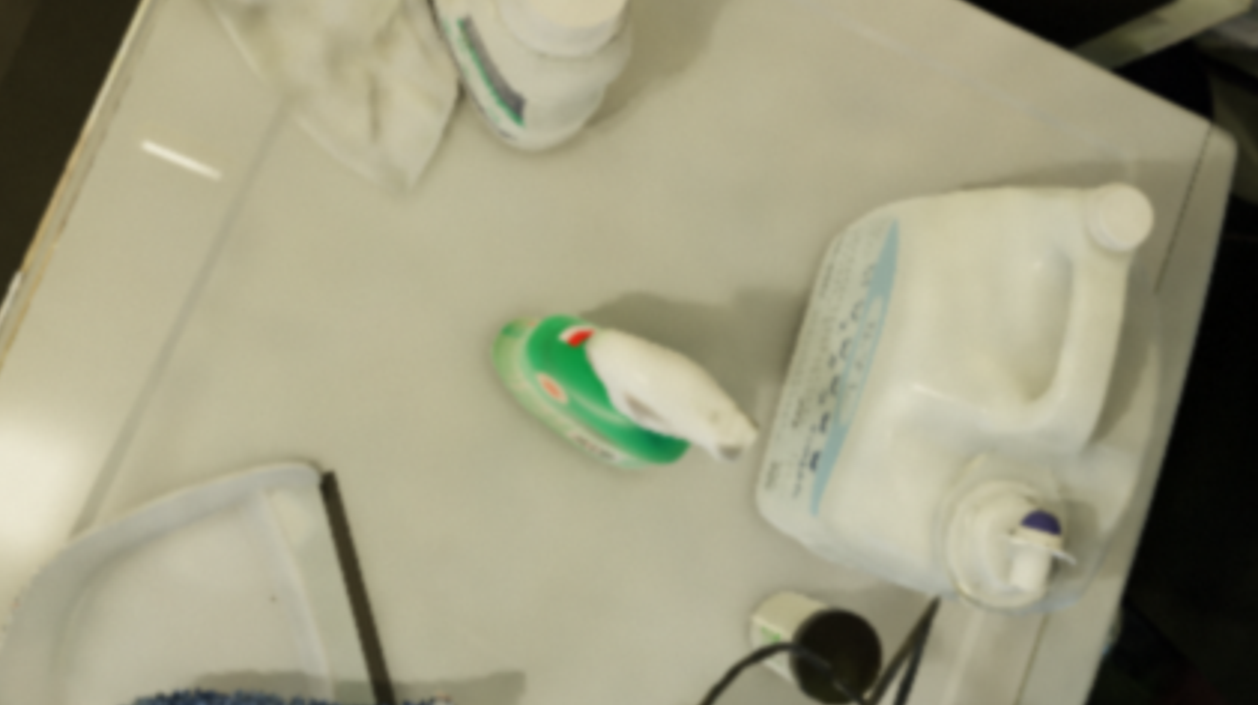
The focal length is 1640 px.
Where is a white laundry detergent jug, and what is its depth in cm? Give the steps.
Position in the image: (880, 449)
Edge pixels: (914, 591), (1035, 188)
Span in pixels = sqrt((1035 - 914)^2 + (591 - 188)^2) = 421 px
Actual span ≈ 21.9 cm
Distance from the camera = focal length * actual span / span in pixels = 1640 * 21.9 / 421 = 85.3 cm
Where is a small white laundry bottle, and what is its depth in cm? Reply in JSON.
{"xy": [548, 94], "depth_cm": 85.7}
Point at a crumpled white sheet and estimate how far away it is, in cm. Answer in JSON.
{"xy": [348, 40], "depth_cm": 97.4}
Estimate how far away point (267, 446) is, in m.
0.939
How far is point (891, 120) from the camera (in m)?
1.066
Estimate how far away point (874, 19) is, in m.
1.070
